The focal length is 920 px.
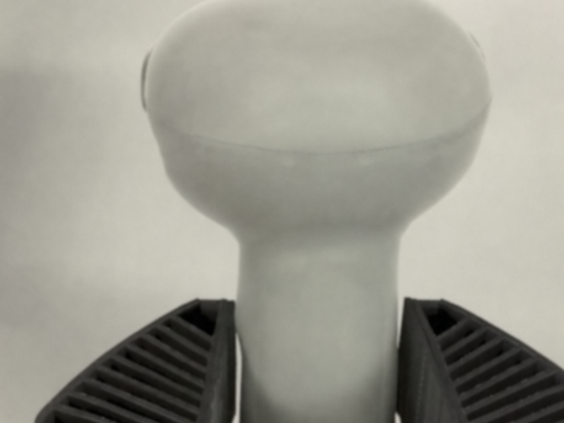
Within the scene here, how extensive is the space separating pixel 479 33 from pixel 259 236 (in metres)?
0.20

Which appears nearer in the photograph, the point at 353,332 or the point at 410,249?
the point at 353,332

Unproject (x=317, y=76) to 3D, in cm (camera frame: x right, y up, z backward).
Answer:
(0.5, 2.0, -14.0)

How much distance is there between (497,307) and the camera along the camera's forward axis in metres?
0.32

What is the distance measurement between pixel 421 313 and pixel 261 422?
0.122ft

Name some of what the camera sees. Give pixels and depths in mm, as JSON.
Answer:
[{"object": "white barcode scanner", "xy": [243, 120], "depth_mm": 142}]

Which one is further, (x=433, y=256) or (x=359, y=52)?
(x=433, y=256)

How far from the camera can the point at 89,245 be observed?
1.030 ft

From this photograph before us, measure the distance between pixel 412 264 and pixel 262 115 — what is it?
0.607ft

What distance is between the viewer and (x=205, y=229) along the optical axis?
316 mm

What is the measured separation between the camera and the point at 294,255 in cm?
15.6

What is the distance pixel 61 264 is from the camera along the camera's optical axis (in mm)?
313

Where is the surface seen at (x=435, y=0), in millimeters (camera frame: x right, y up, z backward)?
(55, 75, -330)

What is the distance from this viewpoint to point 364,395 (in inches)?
6.19

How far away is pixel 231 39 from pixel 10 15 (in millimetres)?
196

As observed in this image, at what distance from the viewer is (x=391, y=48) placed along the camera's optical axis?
14.9 cm

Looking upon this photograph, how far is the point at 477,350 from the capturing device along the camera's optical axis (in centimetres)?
16.3
